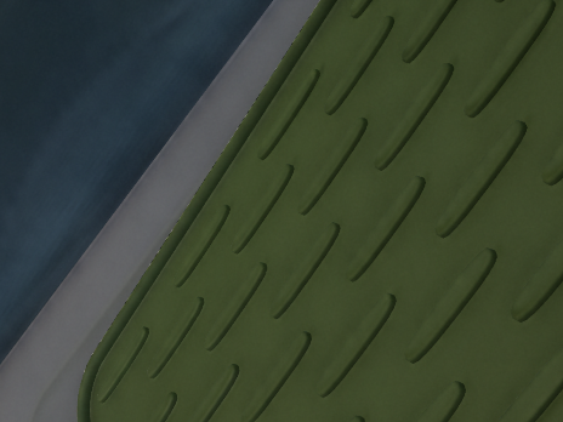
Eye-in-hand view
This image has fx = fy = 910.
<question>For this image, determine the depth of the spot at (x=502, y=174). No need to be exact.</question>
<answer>26 centimeters.</answer>
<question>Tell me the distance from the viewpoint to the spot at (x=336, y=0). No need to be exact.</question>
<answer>Roughly 35 centimeters from the viewpoint.</answer>
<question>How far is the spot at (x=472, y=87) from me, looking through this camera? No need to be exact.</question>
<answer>It's roughly 28 centimeters from the lens.</answer>
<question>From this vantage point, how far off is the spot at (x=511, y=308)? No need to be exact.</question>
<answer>Its depth is about 25 centimeters.</answer>
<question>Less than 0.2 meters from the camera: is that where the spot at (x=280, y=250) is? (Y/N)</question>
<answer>N.</answer>
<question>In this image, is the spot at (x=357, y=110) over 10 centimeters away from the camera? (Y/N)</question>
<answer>Y.</answer>
